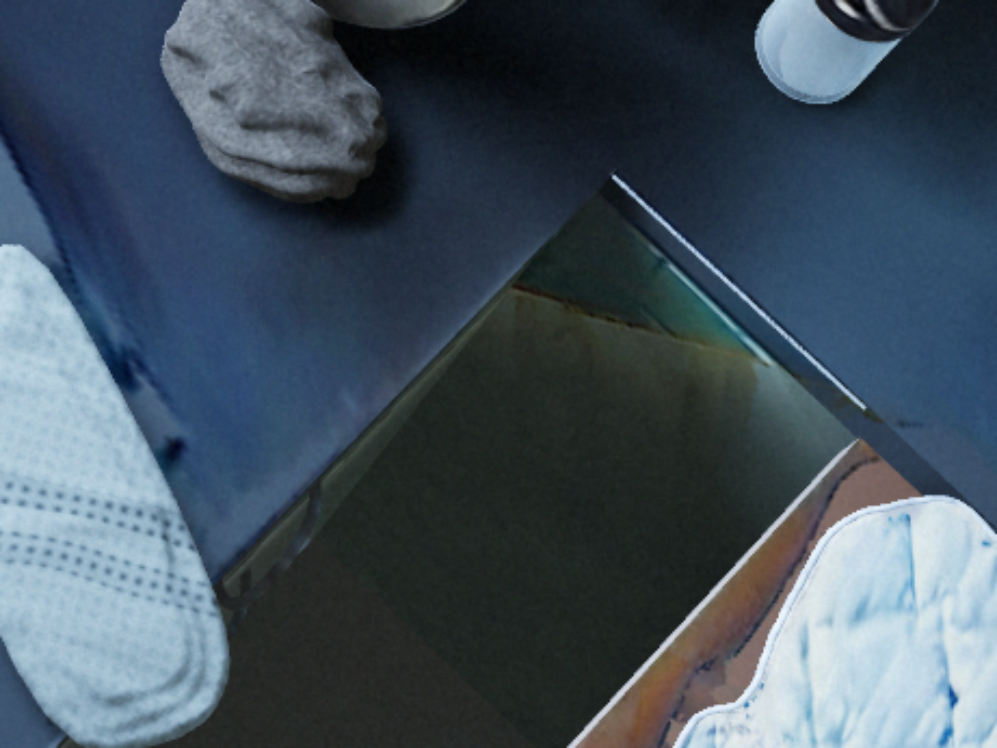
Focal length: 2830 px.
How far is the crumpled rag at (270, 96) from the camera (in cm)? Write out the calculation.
Physical size ≈ 9.0 cm
Endpoints: (197, 136), (345, 57)
Apparent size = √((345 − 197)² + (136 − 57)²) = 168 px
Distance from the camera = focal length × physical size ÷ apparent size = 2830 × 9.0 ÷ 168 = 151.6 cm
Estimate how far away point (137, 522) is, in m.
1.42
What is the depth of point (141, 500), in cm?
142.3
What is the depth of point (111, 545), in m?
1.42
